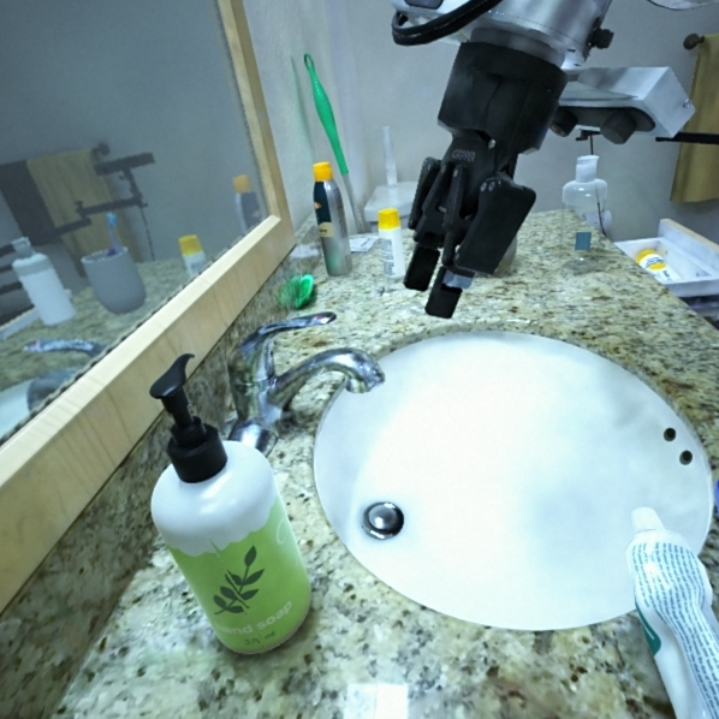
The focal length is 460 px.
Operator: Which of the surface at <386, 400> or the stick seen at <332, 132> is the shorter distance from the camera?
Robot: the surface at <386, 400>
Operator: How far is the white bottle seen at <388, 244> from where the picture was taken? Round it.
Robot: approximately 78 centimetres
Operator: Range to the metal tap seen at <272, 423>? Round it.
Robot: approximately 46 centimetres
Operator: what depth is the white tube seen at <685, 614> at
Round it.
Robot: approximately 23 centimetres
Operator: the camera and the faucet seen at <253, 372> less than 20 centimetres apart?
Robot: no
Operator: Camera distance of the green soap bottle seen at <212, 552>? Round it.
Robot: approximately 23 centimetres
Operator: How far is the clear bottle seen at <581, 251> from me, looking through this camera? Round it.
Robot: approximately 69 centimetres
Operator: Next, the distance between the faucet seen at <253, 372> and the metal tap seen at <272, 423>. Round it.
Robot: approximately 6 centimetres
